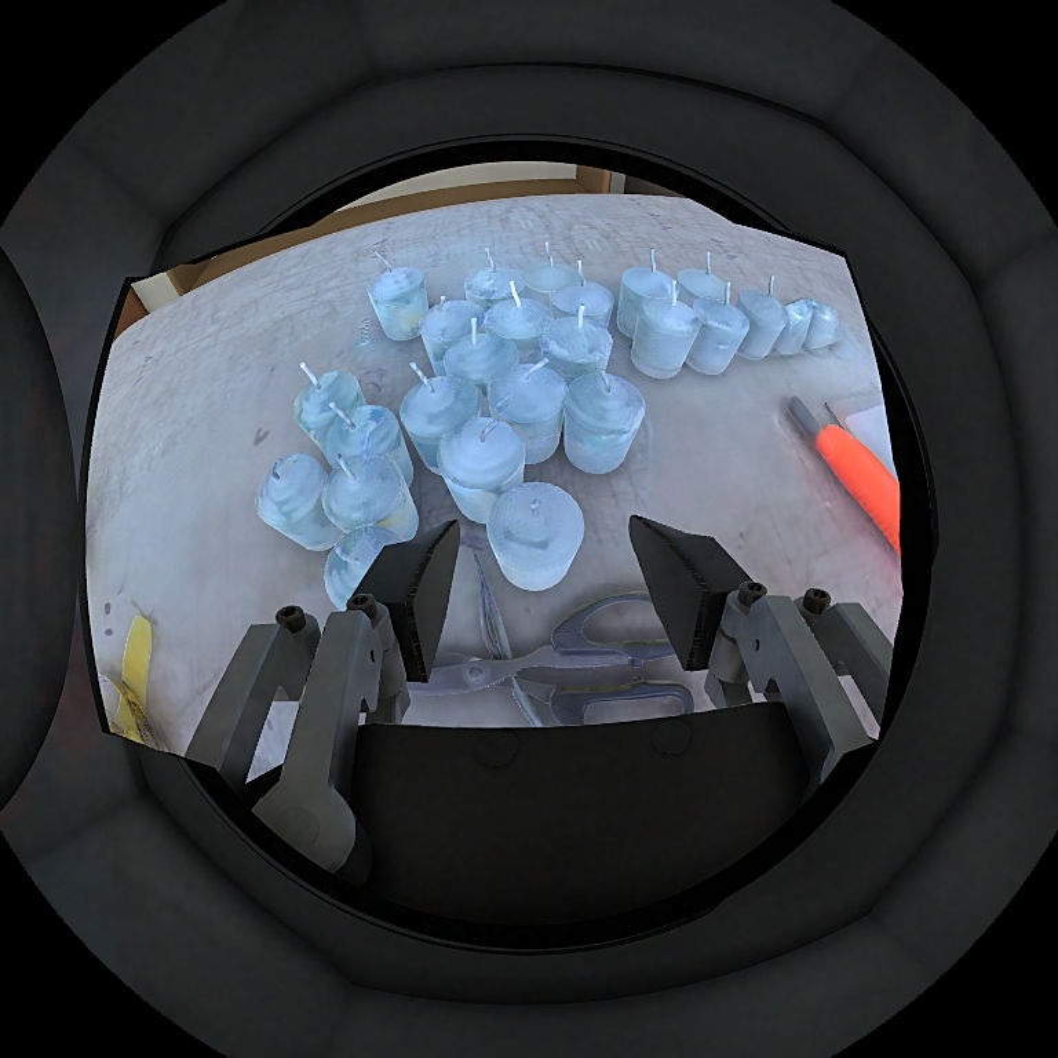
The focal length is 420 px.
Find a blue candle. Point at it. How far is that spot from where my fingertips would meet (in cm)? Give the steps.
Where the fingertips would meet: pixel (544, 525), depth ~ 13.4 cm
Blue candle: pixel (533, 539), depth ~ 15.5 cm
Forward = object depth - fingertip depth = 15.5 - 13.4 = 2.1 cm
Right of the fingertips ~ -0.3 cm
Down from the fingertips ~ 0.5 cm
Distance = sqrt(forward**2 + right**2 + down**2) = sqrt(2.1**2 + (-0.3)**2 + 0.5**2) = 2.2 cm
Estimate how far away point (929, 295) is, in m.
0.01
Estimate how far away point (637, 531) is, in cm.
12.3
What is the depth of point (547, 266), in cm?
22.0
